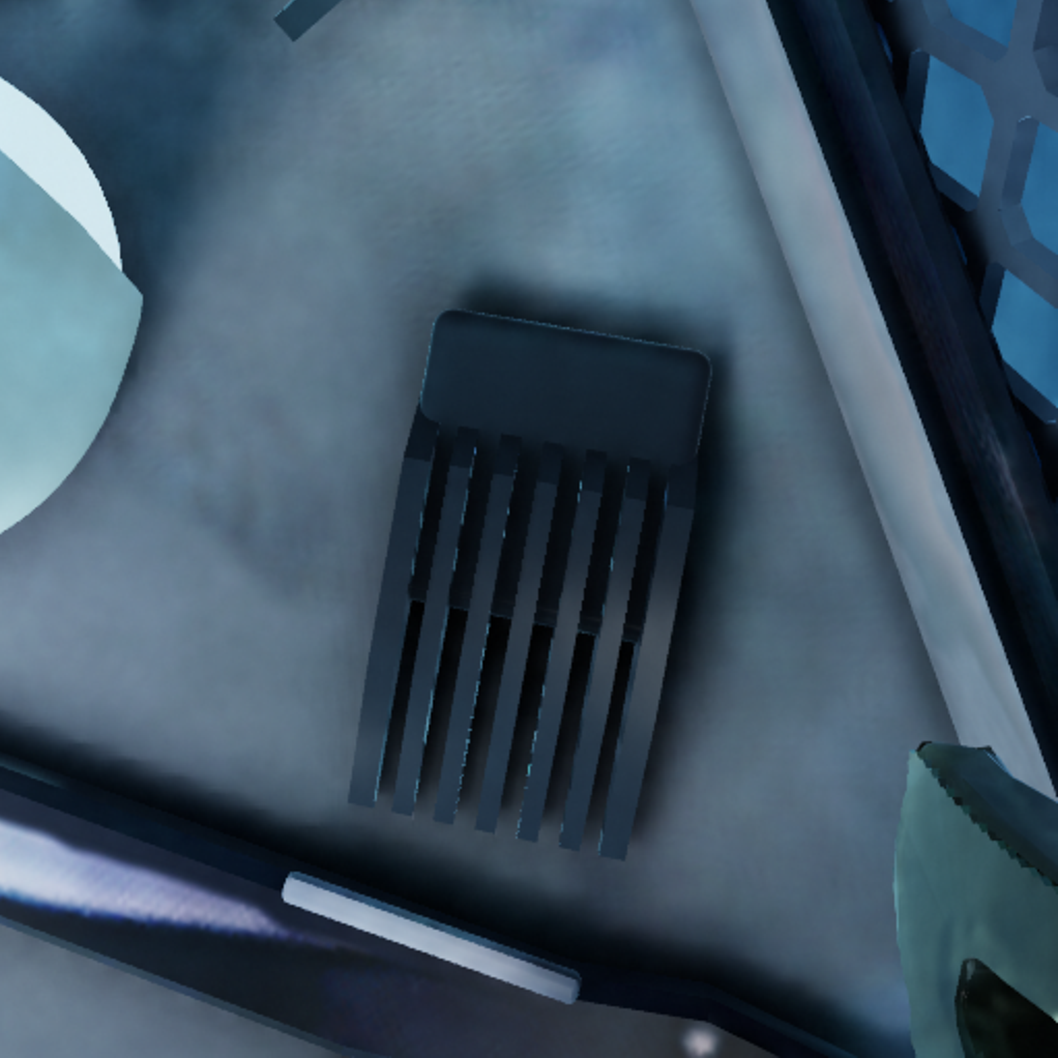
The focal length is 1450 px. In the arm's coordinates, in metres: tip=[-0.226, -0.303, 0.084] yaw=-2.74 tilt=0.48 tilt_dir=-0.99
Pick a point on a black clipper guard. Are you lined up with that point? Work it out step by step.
Black clipper guard: at (539, 473)
Where the gripper would land: (460, 641)
Offset right in the image ~ 0.010 m
Offset up in the image ~ 0.022 m
Image right, in the arm's axes = (cos(yaw), sin(yaw)) = (cos(-2.74), sin(-2.74)) = (-0.920, -0.391)
Image up, in the arm's axes = (-sin(yaw), cos(yaw)) = (0.391, -0.920)
Move = offset right * image right + offset up * image up = 0.010 * (-0.920, -0.391) + 0.022 * (0.391, -0.920) = (-0.001, -0.024) m
Target = tip + move = (-0.226, -0.303) + (-0.001, -0.024) = (-0.227, -0.327) m
Distance to move = sqrt((-0.001)**2 + (-0.024)**2) = 0.024 m
Lined up (within 0.02 m)? 0.024 >= 0.02, so no
